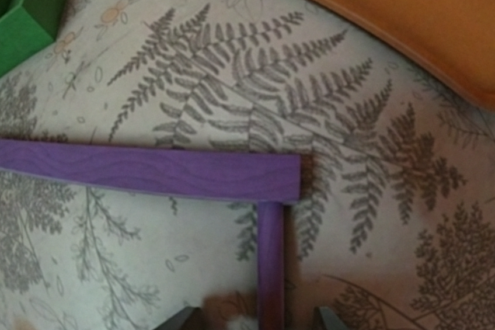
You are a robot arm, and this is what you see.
The gap between the jaw tips and the pole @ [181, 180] is about 52 mm.
The gripper's remaining advance to be level with the basket @ [0, 30] is 33 mm.
For the fingers to line up with the basket @ [0, 30], the hand should shift 151 mm to the left.
